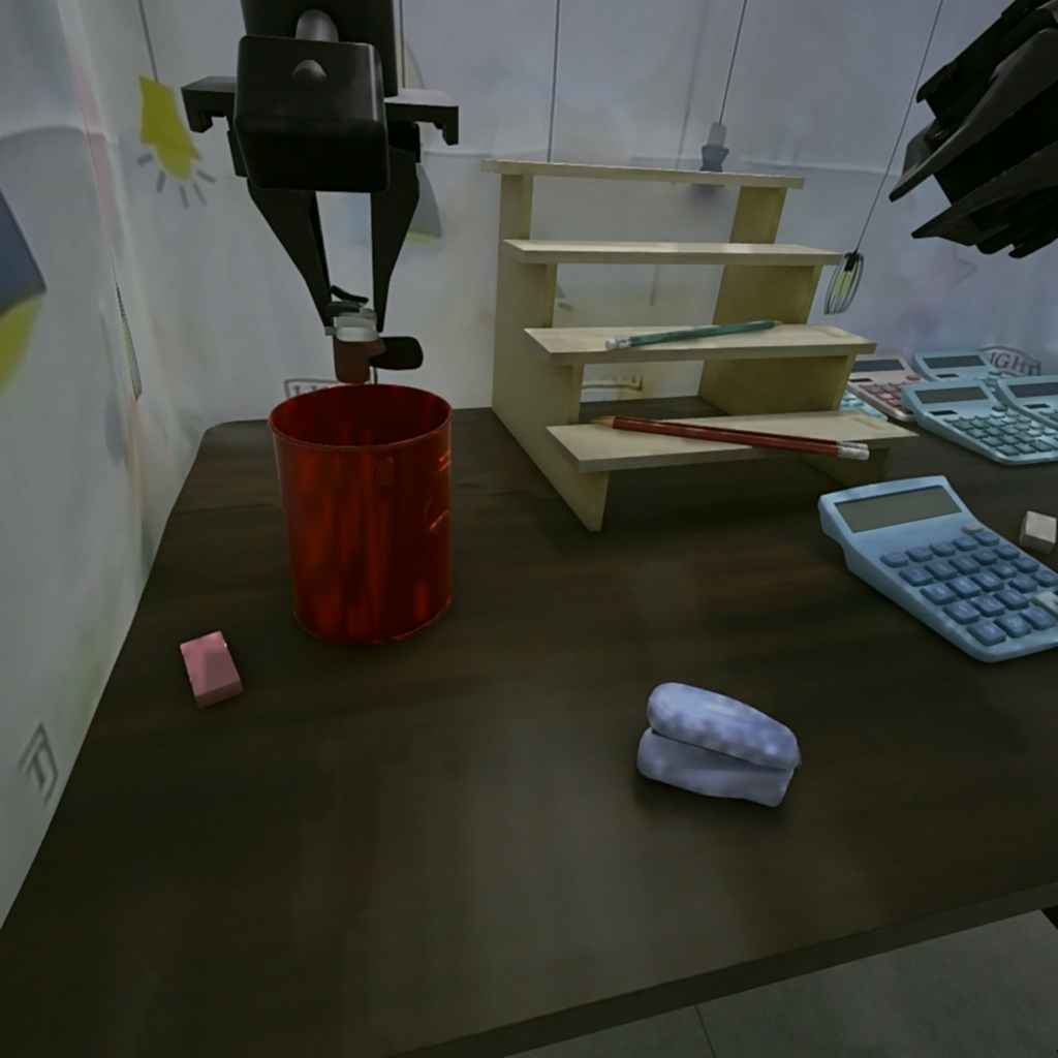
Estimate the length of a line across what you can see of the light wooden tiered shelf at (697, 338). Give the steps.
Physical size ≈ 33.3 cm
Edge pixels: (494, 347), (848, 332)
Apparent size = sqrt((848 - 494)^2 + (347 - 332)^2) = 354 px
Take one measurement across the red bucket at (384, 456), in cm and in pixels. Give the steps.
Physical size ≈ 8.9 cm
Edge pixels: (283, 514), (450, 514)
Apparent size = 450 - 283 = 167 px
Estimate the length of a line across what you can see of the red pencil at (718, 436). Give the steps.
Physical size ≈ 20.5 cm
Edge pixels: (589, 420), (868, 455)
Apparent size = sqrt((868 - 589)^2 + (455 - 420)^2) = 281 px
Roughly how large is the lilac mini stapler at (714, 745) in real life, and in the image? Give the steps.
Physical size ≈ 6.5 cm
Edge pixels: (650, 727), (799, 769)
Apparent size = sqrt((799 - 650)^2 + (769 - 727)^2) = 155 px
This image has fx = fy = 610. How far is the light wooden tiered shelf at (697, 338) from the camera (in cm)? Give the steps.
Depth = focal length * physical size / apparent size = 610 * 33.3 / 354 = 57.4 cm
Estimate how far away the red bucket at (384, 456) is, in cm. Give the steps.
Depth = focal length * physical size / apparent size = 610 * 8.9 / 167 = 32.5 cm
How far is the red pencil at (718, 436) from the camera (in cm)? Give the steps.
Depth = focal length * physical size / apparent size = 610 * 20.5 / 281 = 44.5 cm
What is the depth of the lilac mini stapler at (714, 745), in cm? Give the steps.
Depth = focal length * physical size / apparent size = 610 * 6.5 / 155 = 25.6 cm
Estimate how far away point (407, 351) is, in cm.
30.9
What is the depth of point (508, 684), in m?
0.33
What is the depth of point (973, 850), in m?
0.26
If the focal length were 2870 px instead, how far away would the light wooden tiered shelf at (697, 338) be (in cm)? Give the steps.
Depth = focal length * physical size / apparent size = 2870 * 33.3 / 354 = 270.0 cm
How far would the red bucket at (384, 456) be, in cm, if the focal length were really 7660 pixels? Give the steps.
Depth = focal length * physical size / apparent size = 7660 * 8.9 / 167 = 408.2 cm
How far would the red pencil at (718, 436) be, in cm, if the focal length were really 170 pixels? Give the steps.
Depth = focal length * physical size / apparent size = 170 * 20.5 / 281 = 12.4 cm
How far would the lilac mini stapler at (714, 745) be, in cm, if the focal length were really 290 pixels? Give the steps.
Depth = focal length * physical size / apparent size = 290 * 6.5 / 155 = 12.2 cm
